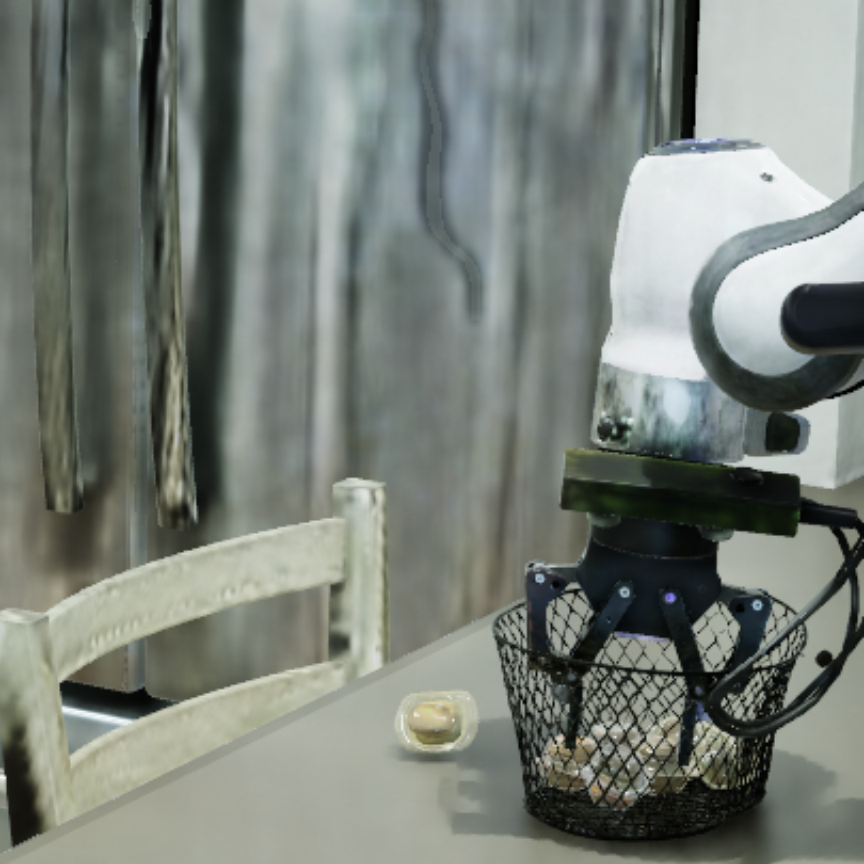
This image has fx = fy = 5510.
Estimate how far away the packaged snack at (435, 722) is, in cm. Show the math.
Actual size ≈ 4.9 cm
Edge pixels: (394, 722), (477, 722)
Apparent size = 477 - 394 = 83 px
Distance from the camera = focal length * actual size / apparent size = 5510 * 4.9 / 83 = 325.3 cm
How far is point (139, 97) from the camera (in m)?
3.98
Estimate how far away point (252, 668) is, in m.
4.13
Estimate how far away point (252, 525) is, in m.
4.10
